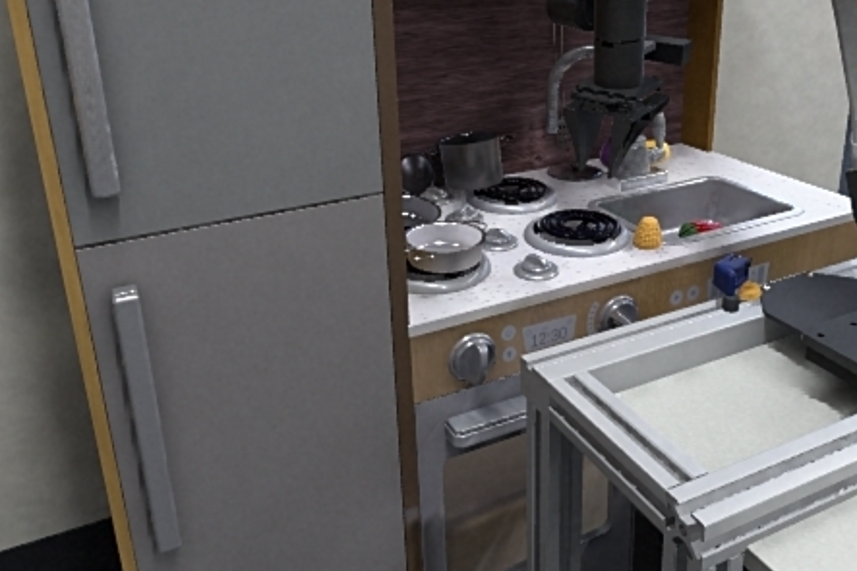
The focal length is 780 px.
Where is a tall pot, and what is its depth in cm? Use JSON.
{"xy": [463, 155], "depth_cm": 109.5}
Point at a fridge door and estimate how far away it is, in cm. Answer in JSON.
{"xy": [296, 316], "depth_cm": 73.3}
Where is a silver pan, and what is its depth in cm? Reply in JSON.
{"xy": [436, 248], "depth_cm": 91.5}
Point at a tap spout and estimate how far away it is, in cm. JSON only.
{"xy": [563, 62], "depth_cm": 113.5}
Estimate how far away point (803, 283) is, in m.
0.80
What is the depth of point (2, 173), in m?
1.01
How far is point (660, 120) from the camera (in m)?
1.17
